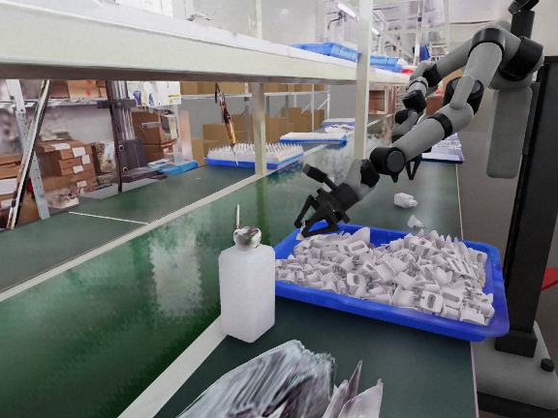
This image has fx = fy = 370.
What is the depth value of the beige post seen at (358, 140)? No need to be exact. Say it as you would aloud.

one hundred forty-three centimetres

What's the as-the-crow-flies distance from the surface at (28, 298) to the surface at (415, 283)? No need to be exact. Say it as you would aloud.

seventy centimetres

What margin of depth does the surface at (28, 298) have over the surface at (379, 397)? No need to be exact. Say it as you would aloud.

thirty-four centimetres

